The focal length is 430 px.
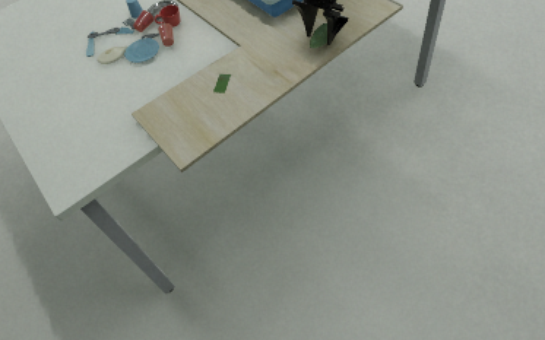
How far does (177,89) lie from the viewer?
1.071 m

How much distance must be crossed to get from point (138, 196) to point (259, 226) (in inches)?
21.51

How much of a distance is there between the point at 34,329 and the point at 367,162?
4.568ft

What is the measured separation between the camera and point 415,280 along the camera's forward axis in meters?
1.498

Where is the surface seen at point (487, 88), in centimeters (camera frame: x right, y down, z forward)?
(94.7, -36.8, 190.7)

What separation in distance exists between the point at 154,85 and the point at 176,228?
756 mm

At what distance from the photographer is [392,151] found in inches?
70.36

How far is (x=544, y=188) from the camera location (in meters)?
1.623

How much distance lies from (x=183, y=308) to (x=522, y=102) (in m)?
1.608

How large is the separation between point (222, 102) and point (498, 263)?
3.634 ft

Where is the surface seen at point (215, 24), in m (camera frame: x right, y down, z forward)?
(-0.166, -0.421, 1.198)

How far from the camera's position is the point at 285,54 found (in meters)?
1.095

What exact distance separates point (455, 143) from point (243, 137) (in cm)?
88.9

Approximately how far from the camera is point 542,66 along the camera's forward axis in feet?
6.356

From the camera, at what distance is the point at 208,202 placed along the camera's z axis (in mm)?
1757

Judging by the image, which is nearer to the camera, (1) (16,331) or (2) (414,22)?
(1) (16,331)

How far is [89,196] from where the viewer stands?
3.118 feet

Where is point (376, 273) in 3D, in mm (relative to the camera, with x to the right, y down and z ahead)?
(355, 353, 1526)

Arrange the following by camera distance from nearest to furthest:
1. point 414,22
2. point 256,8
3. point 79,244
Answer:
point 256,8 → point 79,244 → point 414,22

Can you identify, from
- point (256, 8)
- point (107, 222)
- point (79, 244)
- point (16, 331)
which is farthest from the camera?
point (79, 244)

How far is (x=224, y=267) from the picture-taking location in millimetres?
1599

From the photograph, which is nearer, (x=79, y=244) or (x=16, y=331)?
(x=16, y=331)

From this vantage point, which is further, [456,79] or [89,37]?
[456,79]
